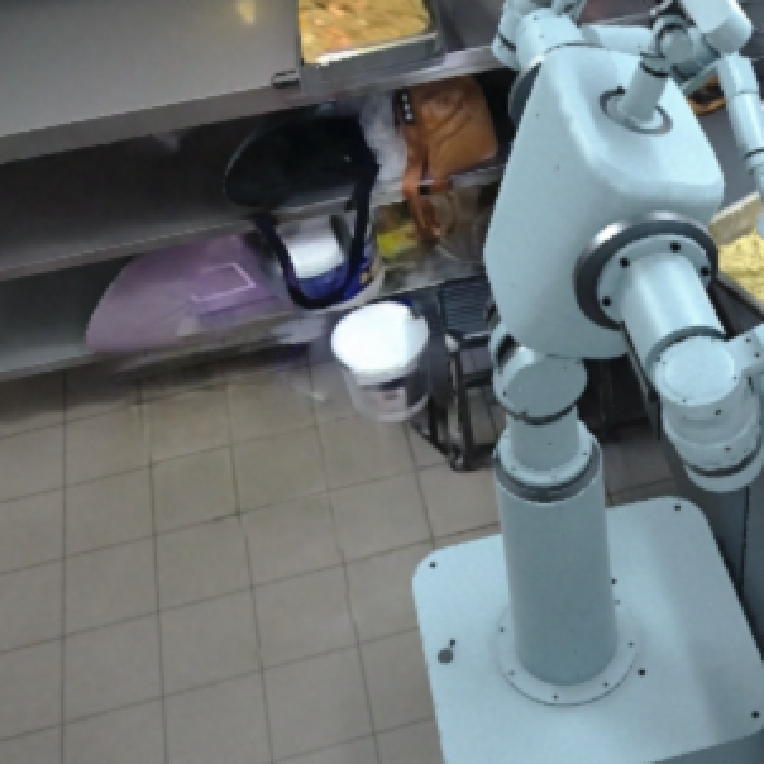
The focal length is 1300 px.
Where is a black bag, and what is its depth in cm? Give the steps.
Location: (309, 163)
Edges: (225, 172), (369, 145)
Size in the image = sqrt((369 - 225)**2 + (172 - 145)**2) = 147 px
True size ~ 32.2 cm
Depth = focal length * true size / size in the image = 1300 * 32.2 / 147 = 284.8 cm
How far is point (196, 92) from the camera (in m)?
2.659
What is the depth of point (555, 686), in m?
2.185
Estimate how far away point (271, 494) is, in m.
2.972
